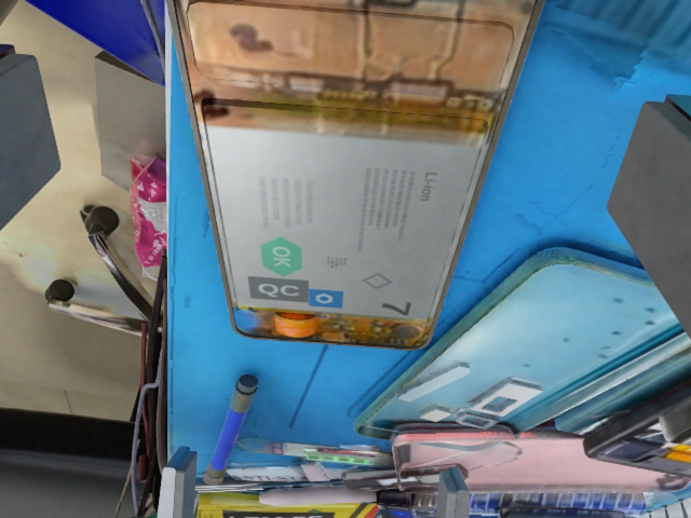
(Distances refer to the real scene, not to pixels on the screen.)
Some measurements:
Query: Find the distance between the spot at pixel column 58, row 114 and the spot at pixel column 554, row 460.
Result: About 42.1 in.
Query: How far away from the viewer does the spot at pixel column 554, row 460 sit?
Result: About 12.2 in.
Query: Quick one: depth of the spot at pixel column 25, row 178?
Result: About 3.2 in.
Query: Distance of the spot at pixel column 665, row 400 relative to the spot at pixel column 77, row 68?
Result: About 40.9 in.
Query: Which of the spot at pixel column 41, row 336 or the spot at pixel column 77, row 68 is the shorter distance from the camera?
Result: The spot at pixel column 77, row 68.
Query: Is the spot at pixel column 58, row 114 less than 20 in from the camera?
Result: No.
